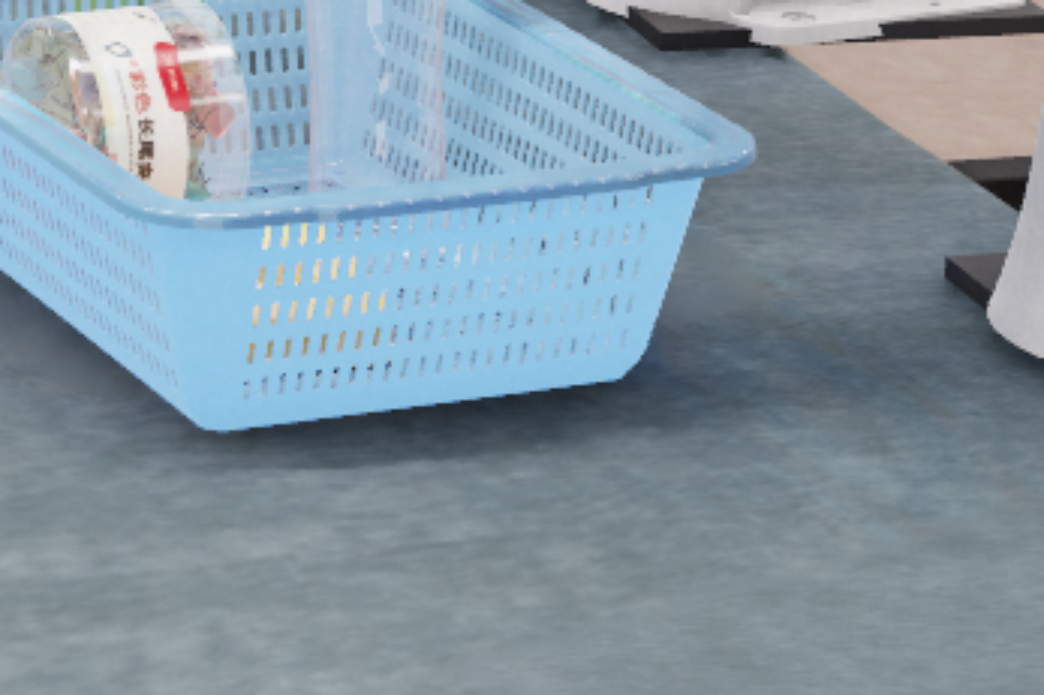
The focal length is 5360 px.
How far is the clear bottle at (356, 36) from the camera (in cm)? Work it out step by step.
Actual span ≈ 5.4 cm
Opposite edges: (309, 36), (441, 36)
Span in pixels = 441 - 309 = 132 px
Depth = focal length × actual span / span in pixels = 5360 × 5.4 / 132 = 219.3 cm
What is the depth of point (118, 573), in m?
1.878
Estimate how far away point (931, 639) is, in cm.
186.0
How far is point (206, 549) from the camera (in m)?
1.904
